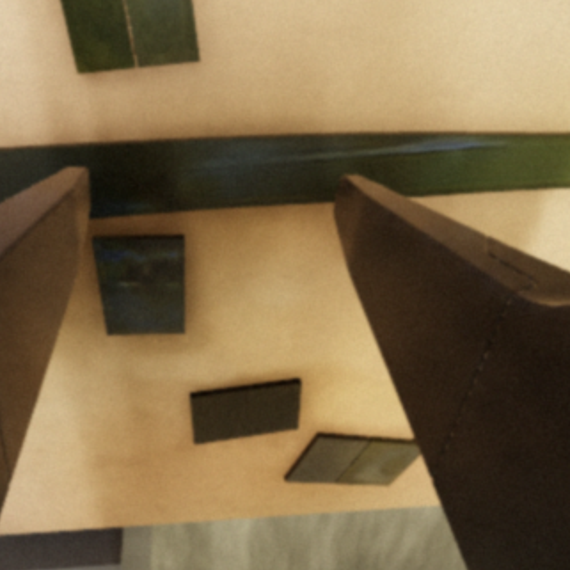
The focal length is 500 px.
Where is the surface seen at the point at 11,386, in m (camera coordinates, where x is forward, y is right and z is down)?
(0.070, -0.040, 0.013)

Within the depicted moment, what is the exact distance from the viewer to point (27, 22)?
9.3 cm

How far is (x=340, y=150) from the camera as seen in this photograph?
0.425ft

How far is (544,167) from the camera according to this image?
0.480 feet

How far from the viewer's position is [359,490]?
24.3cm

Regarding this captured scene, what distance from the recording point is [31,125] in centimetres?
10.9

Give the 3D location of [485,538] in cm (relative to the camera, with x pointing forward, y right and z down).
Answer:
(8.2, 2.4, 3.1)

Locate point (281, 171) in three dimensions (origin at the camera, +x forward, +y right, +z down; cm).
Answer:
(13.0, -0.3, -3.3)

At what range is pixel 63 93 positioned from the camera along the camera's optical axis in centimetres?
10.6

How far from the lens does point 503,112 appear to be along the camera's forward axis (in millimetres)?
135

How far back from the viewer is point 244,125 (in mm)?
122

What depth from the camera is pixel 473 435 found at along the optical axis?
81 mm
